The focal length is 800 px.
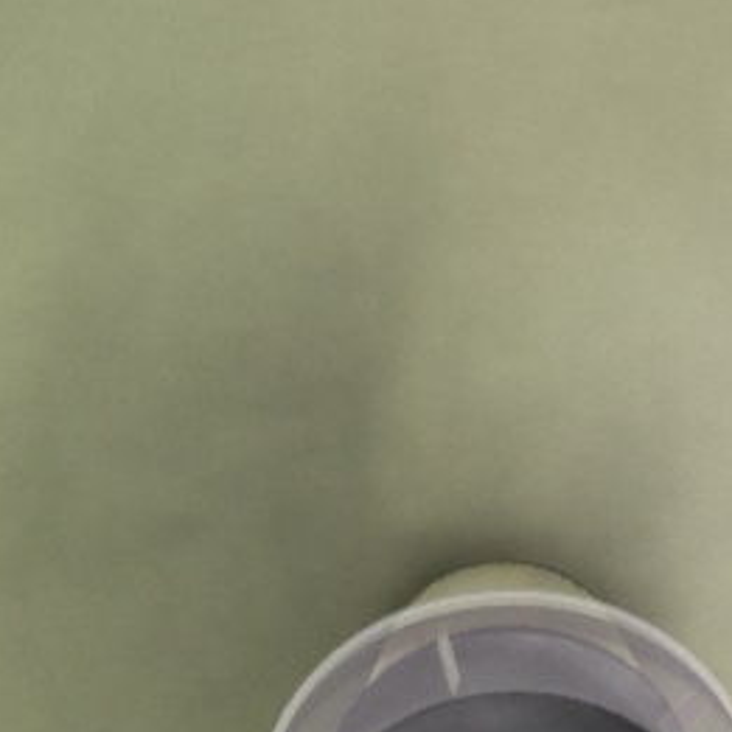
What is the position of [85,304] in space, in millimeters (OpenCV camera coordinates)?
(-67, -17, 183)

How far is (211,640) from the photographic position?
6.84 inches

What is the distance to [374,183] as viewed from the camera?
174mm

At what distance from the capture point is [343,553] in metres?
0.170

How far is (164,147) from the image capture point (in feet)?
0.599

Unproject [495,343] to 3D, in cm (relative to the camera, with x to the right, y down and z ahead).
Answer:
(2.7, -0.5, 16.7)

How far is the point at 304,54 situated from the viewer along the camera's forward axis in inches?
7.04

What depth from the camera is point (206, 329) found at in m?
0.178

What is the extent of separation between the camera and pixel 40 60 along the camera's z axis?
19.1cm

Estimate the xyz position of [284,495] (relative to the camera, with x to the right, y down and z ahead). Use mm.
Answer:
(-18, 27, 173)

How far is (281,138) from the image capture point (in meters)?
0.178

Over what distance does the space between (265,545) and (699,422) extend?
0.099m

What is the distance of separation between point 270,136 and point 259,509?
8.3 cm

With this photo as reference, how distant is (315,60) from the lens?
7.02 inches
